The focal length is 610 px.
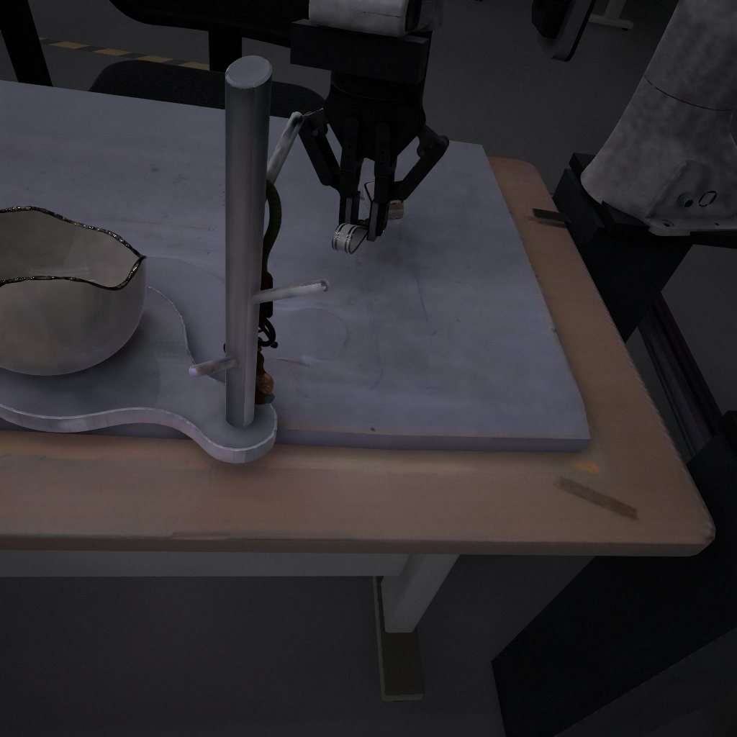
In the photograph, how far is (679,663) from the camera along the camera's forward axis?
57.8 cm

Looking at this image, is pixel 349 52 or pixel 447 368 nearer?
pixel 349 52

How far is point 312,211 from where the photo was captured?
0.668m

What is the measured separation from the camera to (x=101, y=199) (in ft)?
2.022

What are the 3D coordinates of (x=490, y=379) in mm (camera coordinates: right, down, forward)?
(108, 10, 540)

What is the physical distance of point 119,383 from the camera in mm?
446

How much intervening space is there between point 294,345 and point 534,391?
21.5 cm

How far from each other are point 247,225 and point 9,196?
1.346 feet

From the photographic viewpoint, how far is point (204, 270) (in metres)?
0.571

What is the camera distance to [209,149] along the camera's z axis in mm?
717

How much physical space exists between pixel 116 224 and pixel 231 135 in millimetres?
362

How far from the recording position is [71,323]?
39.5 centimetres

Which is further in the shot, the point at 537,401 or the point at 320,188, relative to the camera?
the point at 320,188

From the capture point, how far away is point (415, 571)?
2.528ft

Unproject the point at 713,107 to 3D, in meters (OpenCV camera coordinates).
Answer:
(0.381, -0.288, 0.674)

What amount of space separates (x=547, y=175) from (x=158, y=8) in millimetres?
1440

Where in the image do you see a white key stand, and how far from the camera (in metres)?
[131, 382], 0.449 metres

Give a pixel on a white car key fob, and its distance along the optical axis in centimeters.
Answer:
(345, 232), 49.7 centimeters

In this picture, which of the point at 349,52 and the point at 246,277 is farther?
the point at 349,52
